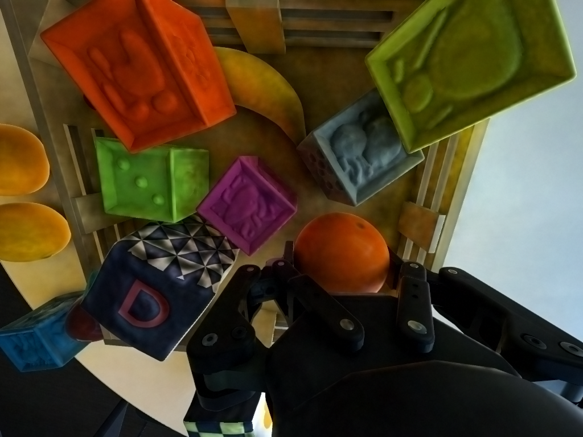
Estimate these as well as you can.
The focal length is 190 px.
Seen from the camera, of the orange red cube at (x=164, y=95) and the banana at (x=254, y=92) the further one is the banana.
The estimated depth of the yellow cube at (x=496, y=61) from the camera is 2.8 inches.
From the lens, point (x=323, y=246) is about 4.8 inches away.
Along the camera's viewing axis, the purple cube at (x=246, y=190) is 5.3 inches out.
